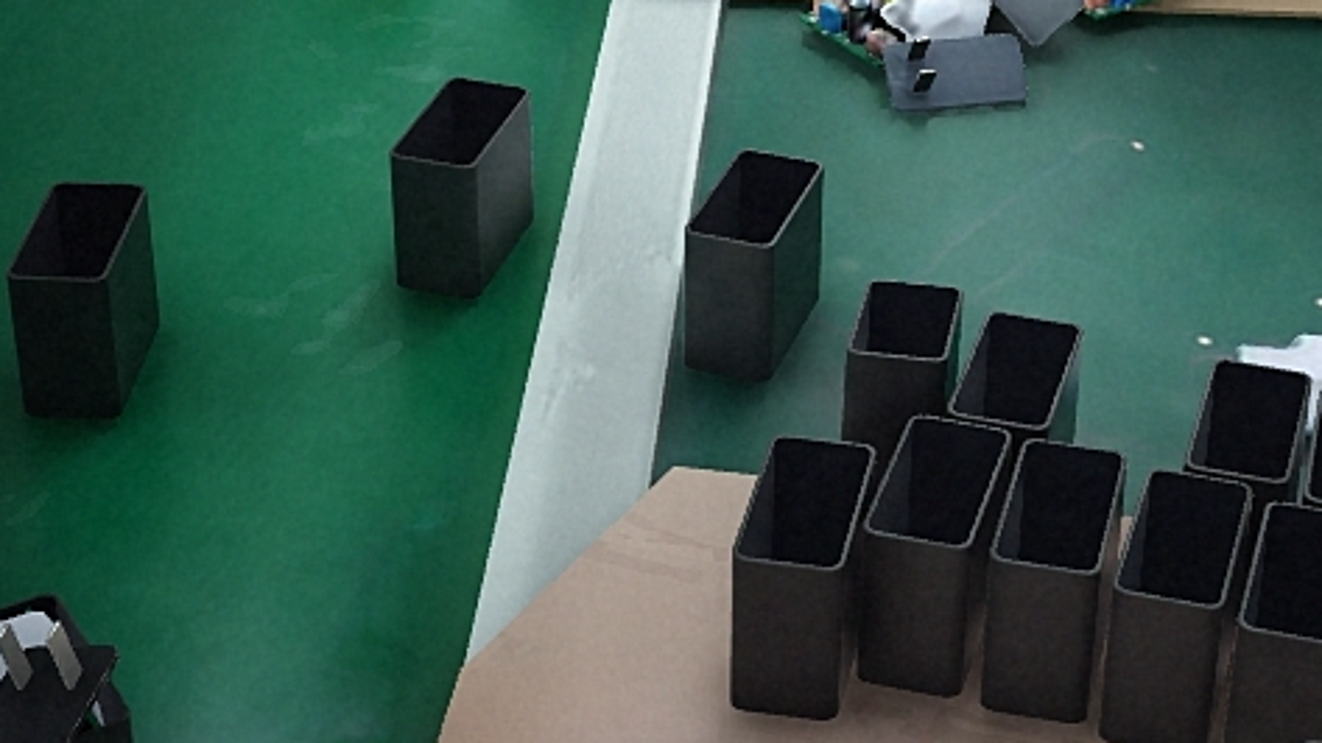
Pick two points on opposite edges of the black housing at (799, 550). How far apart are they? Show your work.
Actual span ~ 7.3 cm
Endpoints: (781, 714), (813, 438)
Span in the image = sqrt((813 - 781)**2 + (714 - 438)**2) = 278 px
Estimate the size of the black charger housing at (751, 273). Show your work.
Actual span ~ 7.5 cm
Endpoints: (748, 379), (756, 151)
Span in the image = sqrt((756 - 748)**2 + (379 - 151)**2) = 228 px
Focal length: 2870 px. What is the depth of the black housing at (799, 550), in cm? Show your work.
Depth = focal length * actual span / span in the image = 2870 * 7.3 / 278 = 75.4 cm
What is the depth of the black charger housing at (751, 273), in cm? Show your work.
Depth = focal length * actual span / span in the image = 2870 * 7.5 / 228 = 94.4 cm
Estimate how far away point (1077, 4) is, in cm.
107.4
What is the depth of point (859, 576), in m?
0.750
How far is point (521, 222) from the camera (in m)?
0.947
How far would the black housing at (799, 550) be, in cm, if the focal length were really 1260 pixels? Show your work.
Depth = focal length * actual span / span in the image = 1260 * 7.3 / 278 = 33.1 cm
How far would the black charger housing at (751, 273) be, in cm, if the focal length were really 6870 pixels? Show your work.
Depth = focal length * actual span / span in the image = 6870 * 7.5 / 228 = 226.0 cm
